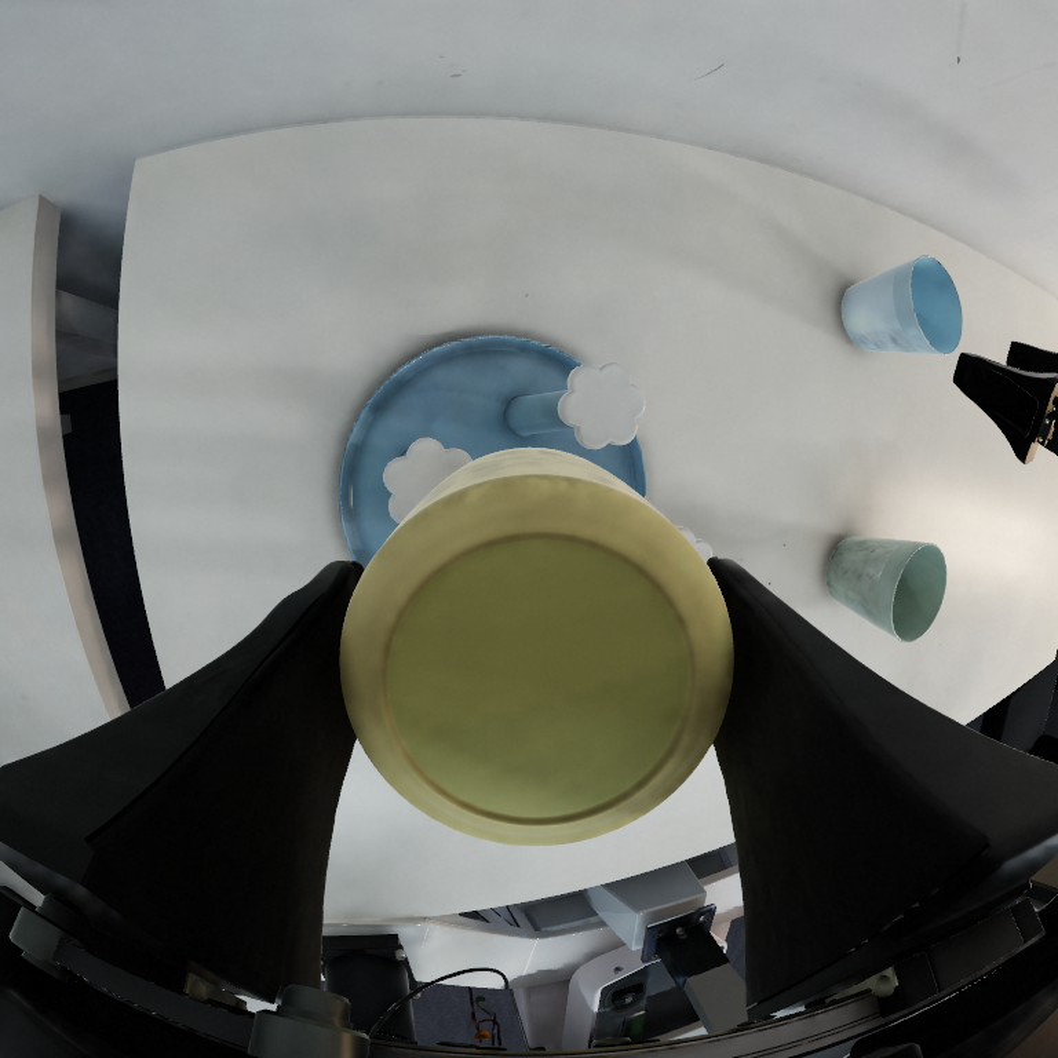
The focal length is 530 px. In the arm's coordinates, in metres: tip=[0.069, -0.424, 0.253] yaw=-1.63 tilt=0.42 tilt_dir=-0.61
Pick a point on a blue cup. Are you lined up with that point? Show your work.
Blue cup: at (923, 324)
Spot straight below the gripper: (444, 490)
Error right in the image ≈ 0.367 m
Error up in the image ≈ 0.138 m
Image right, in the arm's axes = (cos(yaw), sin(yaw)) = (cos(-1.63), sin(-1.63)) = (-0.059, -0.998)
Image up, in the arm's axes = (-sin(yaw), cos(yaw)) = (0.998, -0.059)
Move = error right · image right + error up · image up = 0.367 · (-0.059, -0.998) + 0.138 · (0.998, -0.059) = (0.116, -0.374) m
New position = tip + move = (0.069, -0.424) + (0.116, -0.374) = (0.185, -0.798) m
Distance to move = √(0.116² + (-0.374)²) = 0.392 m
Lined up (within 0.02 m)? 0.392 ≥ 0.02, so no
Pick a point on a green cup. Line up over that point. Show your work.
Green cup: at (861, 566)
Spot straight below the gripper: (444, 490)
Error right in the image ≈ 0.295 m
Error up in the image ≈ -0.056 m
Image right, in the arm's axes = (cos(yaw), sin(yaw)) = (cos(-1.63), sin(-1.63)) = (-0.059, -0.998)
Image up, in the arm's axes = (-sin(yaw), cos(yaw)) = (0.998, -0.059)
Move = error right · image right + error up · image up = 0.295 · (-0.059, -0.998) + (-0.056) · (0.998, -0.059) = (-0.073, -0.291) m
New position = tip + move = (0.069, -0.424) + (-0.073, -0.291) = (-0.004, -0.715) m
Distance to move = √((-0.073)² + (-0.291)²) = 0.300 m
Lined up before moving (within 0.02 m)? 0.300 ≥ 0.02, so no
